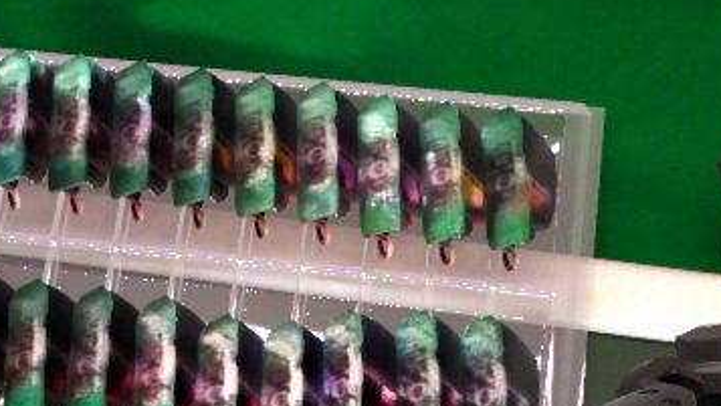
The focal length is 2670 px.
the spot at pixel (330, 209) depth value (cm) = 123
the spot at pixel (435, 112) depth value (cm) = 127
the spot at pixel (645, 21) depth value (cm) = 136
the spot at pixel (584, 57) depth value (cm) = 135
the spot at pixel (342, 336) depth value (cm) = 120
the spot at pixel (71, 342) depth value (cm) = 120
depth at the spot at pixel (528, 386) (cm) = 122
point-to-point distance the spot at pixel (435, 112)–the spot at pixel (528, 386) (cm) = 14
